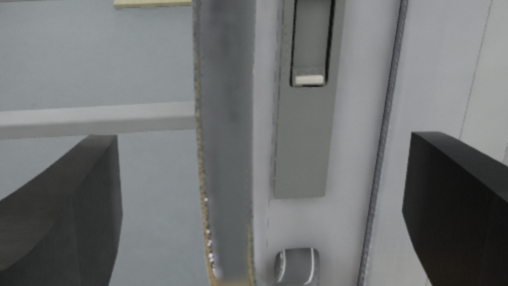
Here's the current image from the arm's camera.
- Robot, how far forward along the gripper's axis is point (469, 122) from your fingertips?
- The fingertips would draw even with point (469, 122) after a forward move of 14.9 cm.
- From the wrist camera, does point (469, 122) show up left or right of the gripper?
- To center on point (469, 122), the arm must translate right.
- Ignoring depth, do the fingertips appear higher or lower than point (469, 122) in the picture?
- In the picture, the fingertips appear lower than point (469, 122).
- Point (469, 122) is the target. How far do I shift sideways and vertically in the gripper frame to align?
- The in-plane displacement from the gripper axis to point (469, 122) amounts to 10.9 cm right and 6.5 cm down.
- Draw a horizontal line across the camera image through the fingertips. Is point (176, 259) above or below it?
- In the camera image, point (176, 259) is below the fingertips.
